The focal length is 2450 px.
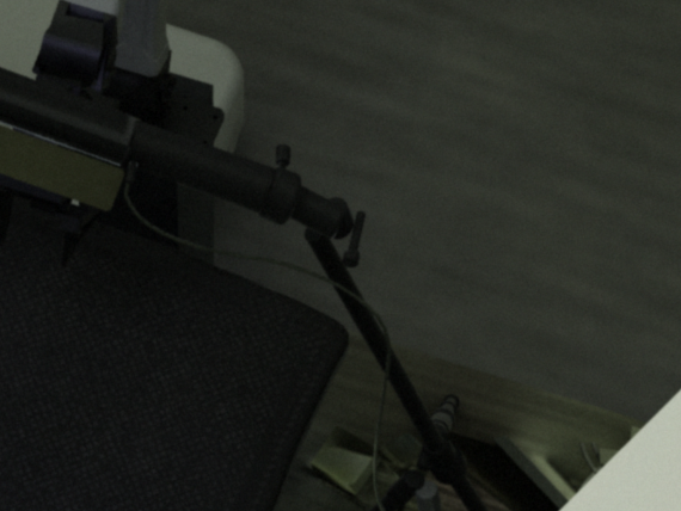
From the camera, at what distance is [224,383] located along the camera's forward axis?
9.685 feet

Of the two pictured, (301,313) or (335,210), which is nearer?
(335,210)

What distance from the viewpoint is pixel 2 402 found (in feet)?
9.605

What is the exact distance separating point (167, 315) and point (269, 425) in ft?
0.627

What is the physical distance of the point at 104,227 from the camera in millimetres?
3086

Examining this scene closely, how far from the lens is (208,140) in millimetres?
3099

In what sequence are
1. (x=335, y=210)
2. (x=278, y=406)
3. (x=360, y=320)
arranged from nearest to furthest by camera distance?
1. (x=335, y=210)
2. (x=360, y=320)
3. (x=278, y=406)

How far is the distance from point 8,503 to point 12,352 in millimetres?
195

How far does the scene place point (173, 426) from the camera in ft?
9.590

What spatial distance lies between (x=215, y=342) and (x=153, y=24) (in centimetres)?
39.3

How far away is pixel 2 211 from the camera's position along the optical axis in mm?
2736

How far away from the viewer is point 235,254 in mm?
2360

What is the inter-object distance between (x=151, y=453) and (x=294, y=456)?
171 mm

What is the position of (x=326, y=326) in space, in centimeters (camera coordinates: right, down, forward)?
(-1.7, 8.7, 299.4)

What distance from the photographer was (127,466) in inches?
114.06

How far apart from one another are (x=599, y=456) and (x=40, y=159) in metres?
1.634

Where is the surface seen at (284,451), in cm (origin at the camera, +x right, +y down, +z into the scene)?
(-6.6, 23.4, 291.3)

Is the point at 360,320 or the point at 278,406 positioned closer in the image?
the point at 360,320

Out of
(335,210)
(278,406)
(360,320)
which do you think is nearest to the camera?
(335,210)

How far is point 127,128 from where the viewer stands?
2296mm

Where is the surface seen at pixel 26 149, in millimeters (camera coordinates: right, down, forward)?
(-294, -99, 2287)

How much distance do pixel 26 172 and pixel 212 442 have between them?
0.707 metres
